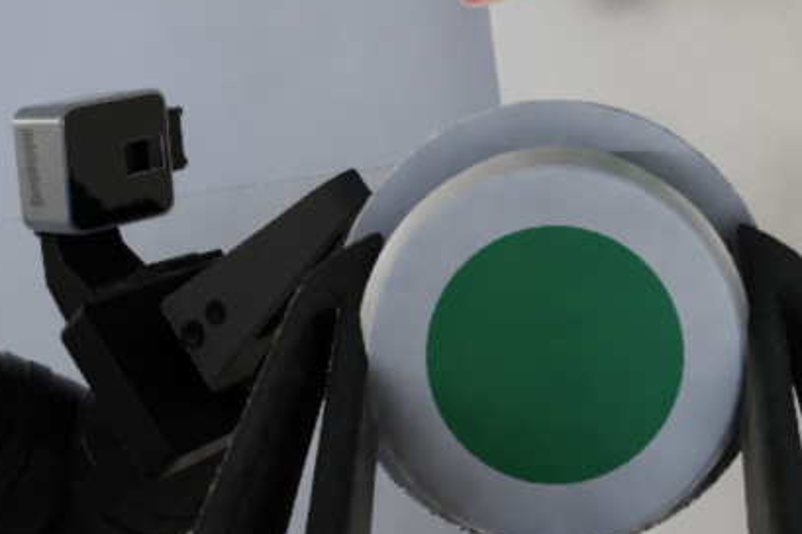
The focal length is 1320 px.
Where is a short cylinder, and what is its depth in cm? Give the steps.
Pixel: (561, 230)
Endpoints: (361, 310), (746, 339)
Size in pixels = sqrt((746 - 361)**2 + (339 - 310)**2) = 386 px
Physical size ~ 3.6 cm
Depth = focal length * physical size / size in pixels = 1320 * 3.6 / 386 = 12.3 cm
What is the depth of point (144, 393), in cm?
34.8
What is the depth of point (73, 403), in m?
0.42
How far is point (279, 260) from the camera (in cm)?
34.0
